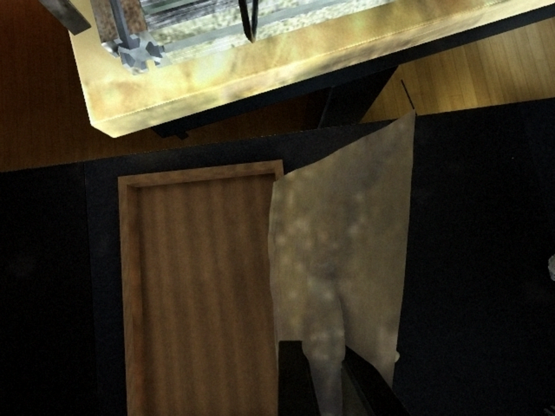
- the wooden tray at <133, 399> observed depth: 219 mm
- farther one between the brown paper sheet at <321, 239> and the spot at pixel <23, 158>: The spot at pixel <23, 158>
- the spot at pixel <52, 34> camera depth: 1087 mm
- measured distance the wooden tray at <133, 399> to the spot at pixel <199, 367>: 59 mm
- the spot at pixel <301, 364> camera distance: 52 mm
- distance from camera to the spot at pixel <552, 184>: 265 mm
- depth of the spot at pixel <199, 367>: 238 mm
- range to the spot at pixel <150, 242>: 250 mm
